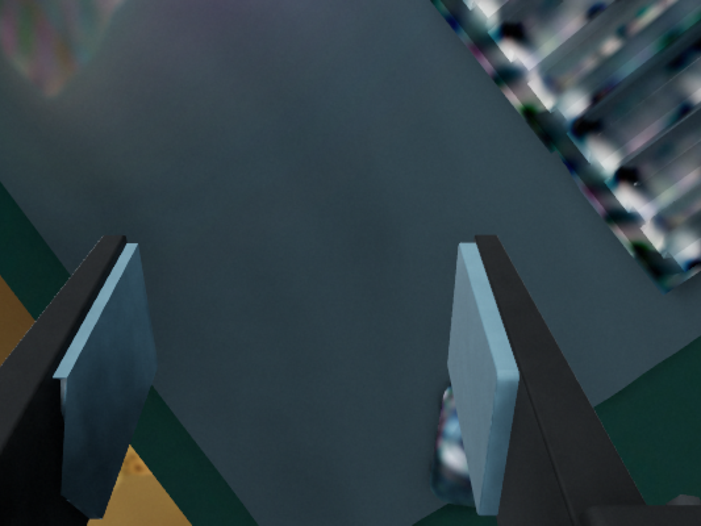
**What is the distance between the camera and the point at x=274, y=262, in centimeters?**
21.2 cm

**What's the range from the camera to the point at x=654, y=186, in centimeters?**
19.0 cm

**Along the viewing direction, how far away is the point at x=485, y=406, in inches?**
4.1 in

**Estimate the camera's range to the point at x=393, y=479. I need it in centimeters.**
23.5 cm

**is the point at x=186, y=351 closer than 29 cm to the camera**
Yes

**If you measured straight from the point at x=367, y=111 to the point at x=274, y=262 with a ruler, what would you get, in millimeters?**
53 mm

